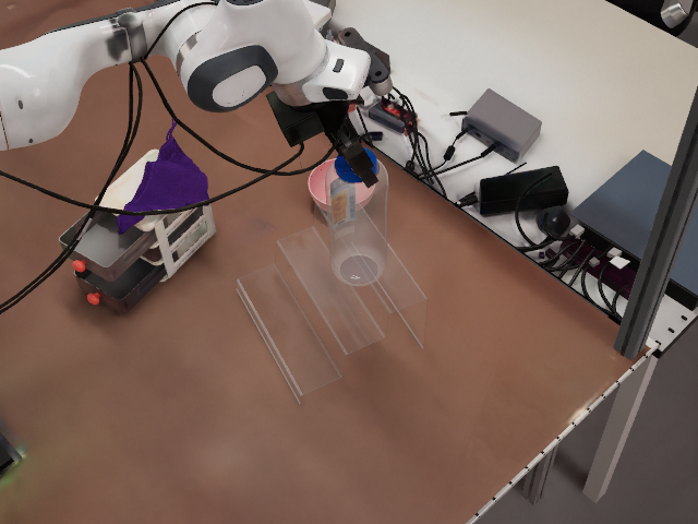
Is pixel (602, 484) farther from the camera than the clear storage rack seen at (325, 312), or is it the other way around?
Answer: Pixel (602, 484)
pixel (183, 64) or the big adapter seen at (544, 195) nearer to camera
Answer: Pixel (183, 64)
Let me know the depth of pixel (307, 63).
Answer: 3.9 ft
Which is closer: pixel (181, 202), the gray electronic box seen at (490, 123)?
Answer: Pixel (181, 202)
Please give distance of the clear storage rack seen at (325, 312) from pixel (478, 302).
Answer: 1.0 ft
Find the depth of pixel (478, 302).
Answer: 5.8 ft
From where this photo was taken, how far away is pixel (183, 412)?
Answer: 5.4 ft
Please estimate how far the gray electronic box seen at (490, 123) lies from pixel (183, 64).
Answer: 3.3 ft
